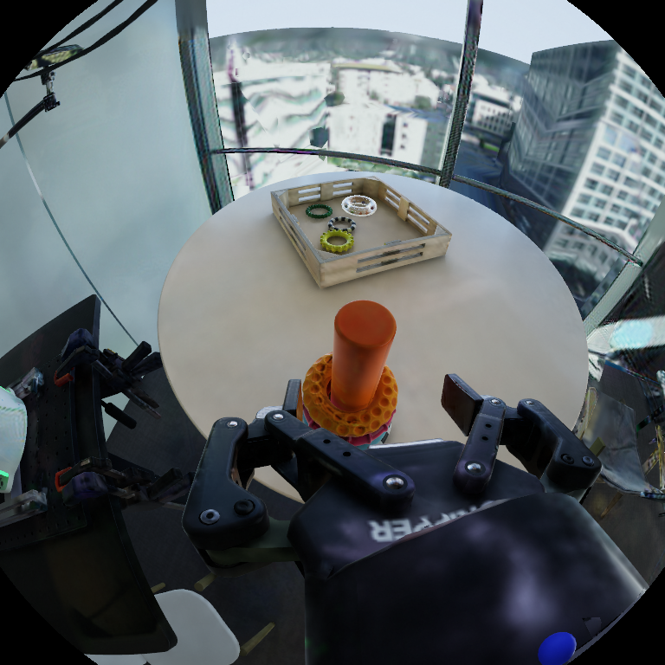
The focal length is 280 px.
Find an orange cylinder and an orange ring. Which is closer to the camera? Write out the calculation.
Orange cylinder: pixel (358, 345), depth ≈ 16.4 cm
Orange ring: pixel (316, 371), depth ≈ 25.4 cm
Comparison: 16.4 < 25.4
Answer: orange cylinder
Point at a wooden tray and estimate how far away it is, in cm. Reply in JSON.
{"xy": [372, 246], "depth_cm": 53.4}
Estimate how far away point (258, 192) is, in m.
0.694
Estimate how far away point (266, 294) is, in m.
0.454
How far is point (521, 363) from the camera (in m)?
0.382
